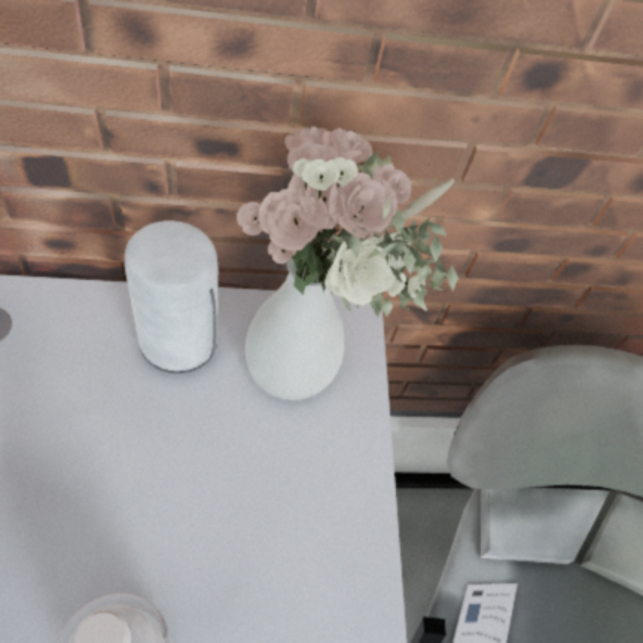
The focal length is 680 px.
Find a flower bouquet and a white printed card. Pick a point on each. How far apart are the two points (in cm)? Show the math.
Flower bouquet: at (308, 212), depth ≈ 57.5 cm
White printed card: at (472, 625), depth ≈ 98.7 cm
Gap across the image ≈ 57.3 cm
Depth gap = 98.7 − 57.5 = 41.2 cm
Total distance = √(gap across the image² + depth gap²) = √(57.3² + 41.2²) = 70.6 cm
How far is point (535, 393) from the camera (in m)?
0.88
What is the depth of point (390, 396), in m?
1.23
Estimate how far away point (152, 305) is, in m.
0.68
